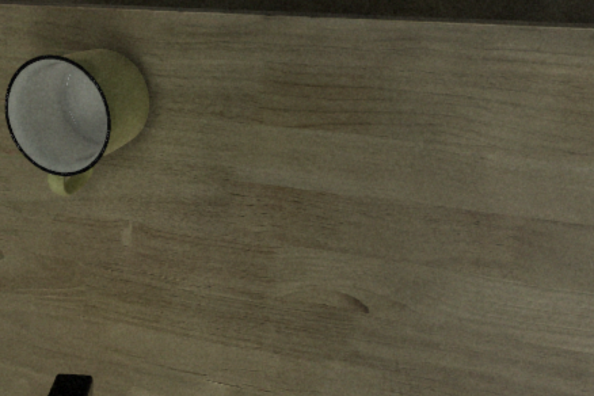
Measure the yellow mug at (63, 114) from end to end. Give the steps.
Physical size: about 11.7 cm
Edge pixels: (22, 154), (124, 56)
Apparent size = sqrt((124 - 22)^2 + (154 - 56)^2) = 141 px
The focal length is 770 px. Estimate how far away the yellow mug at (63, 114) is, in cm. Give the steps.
Depth = focal length * physical size / apparent size = 770 * 11.7 / 141 = 63.9 cm
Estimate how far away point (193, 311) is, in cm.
72.0
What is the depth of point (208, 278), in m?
0.701
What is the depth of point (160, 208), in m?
0.696
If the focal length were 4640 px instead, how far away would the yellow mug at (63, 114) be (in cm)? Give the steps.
Depth = focal length * physical size / apparent size = 4640 * 11.7 / 141 = 385.0 cm
